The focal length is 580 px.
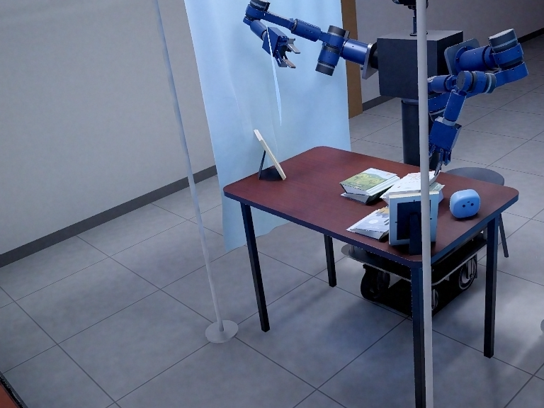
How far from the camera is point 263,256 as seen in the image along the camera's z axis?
11.114 feet

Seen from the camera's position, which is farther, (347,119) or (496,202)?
(347,119)

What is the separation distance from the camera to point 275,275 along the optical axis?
10.456ft

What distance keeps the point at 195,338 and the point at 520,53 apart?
72.59 inches

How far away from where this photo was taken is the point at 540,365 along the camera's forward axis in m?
2.319

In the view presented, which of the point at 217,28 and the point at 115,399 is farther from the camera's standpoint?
the point at 115,399

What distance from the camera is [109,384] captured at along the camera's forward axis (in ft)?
8.354

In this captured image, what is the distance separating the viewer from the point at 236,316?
288.7 cm

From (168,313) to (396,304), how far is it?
3.755ft

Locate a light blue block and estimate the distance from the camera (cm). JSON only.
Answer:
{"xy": [463, 200], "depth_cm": 191.0}

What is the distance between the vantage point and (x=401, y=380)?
2341mm

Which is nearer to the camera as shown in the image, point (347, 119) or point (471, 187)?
point (471, 187)

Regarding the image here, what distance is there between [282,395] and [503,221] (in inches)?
71.10

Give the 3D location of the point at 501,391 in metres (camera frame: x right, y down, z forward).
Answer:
(0.877, 0.715, 2.221)

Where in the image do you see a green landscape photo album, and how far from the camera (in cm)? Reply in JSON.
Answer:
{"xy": [365, 181], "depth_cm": 219.5}

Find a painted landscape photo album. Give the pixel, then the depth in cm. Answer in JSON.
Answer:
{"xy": [377, 228], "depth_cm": 190.3}

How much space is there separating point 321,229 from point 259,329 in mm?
919

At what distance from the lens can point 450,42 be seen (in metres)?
2.268

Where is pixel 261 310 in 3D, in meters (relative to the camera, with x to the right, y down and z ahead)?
(-0.047, 0.492, 2.686)

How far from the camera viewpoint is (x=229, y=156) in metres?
2.448
